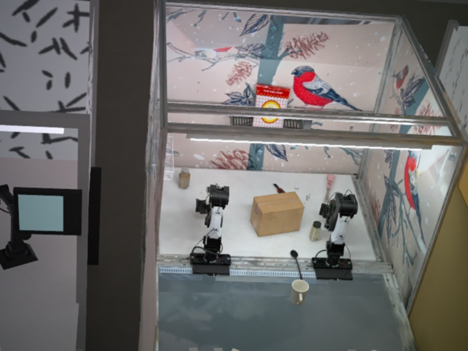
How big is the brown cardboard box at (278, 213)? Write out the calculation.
Real size ≈ 28.1 cm
Opposite edges: (250, 217), (304, 210)
Size in pixels = √((304 - 250)² + (217 - 210)²) = 54 px
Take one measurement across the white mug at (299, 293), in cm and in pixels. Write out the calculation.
Real size ≈ 12.9 cm
Opposite edges: (298, 305), (301, 279)
Size in pixels = √((301 - 298)² + (305 - 279)²) = 26 px
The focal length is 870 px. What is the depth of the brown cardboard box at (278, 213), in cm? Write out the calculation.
Distance = focal length · real size / size in pixels = 870 · 28.1 / 54 = 452.7 cm
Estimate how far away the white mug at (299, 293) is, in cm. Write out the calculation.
Distance = focal length · real size / size in pixels = 870 · 12.9 / 26 = 431.7 cm
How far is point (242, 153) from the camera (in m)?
4.884
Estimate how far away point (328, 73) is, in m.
4.610
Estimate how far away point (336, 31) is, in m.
4.447
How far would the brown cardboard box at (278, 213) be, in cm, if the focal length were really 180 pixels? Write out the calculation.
Distance = focal length · real size / size in pixels = 180 · 28.1 / 54 = 93.7 cm
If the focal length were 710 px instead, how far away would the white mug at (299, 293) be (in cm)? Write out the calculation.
Distance = focal length · real size / size in pixels = 710 · 12.9 / 26 = 352.3 cm
